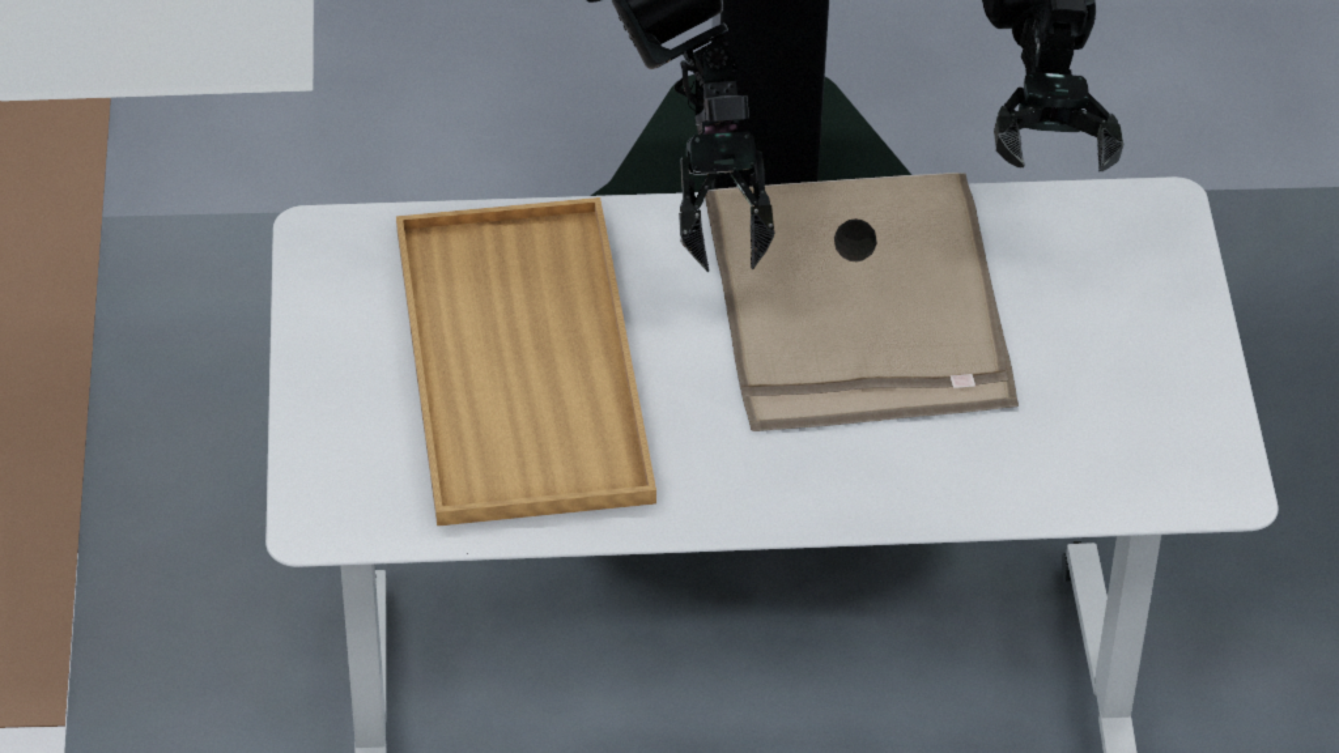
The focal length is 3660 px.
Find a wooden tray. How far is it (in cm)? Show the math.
Location: (593, 501)
Endpoints: (436, 516), (649, 495)
Apparent size = √((649 − 436)² + (516 − 495)²) = 214 px
Physical size ≈ 25.2 cm
Depth = focal length × physical size ÷ apparent size = 3660 × 25.2 ÷ 214 = 431.0 cm
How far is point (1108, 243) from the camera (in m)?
4.632
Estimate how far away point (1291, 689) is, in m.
5.162
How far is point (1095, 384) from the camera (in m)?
4.464
